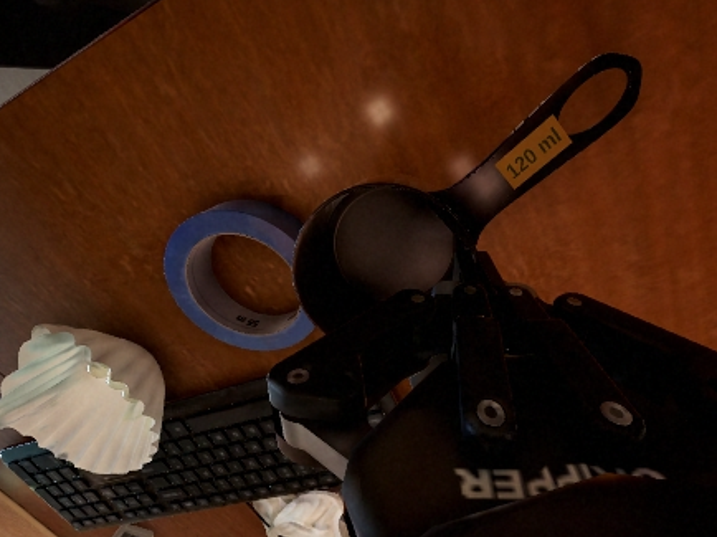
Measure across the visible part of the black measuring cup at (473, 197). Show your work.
Actual size ≈ 14.7 cm
Endpoints: (295, 291), (619, 121)
Size in the image = √((619 − 295)² + (291 − 121)²) = 366 px
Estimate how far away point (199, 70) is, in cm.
21.1
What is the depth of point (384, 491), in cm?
6.4
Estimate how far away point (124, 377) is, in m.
0.275
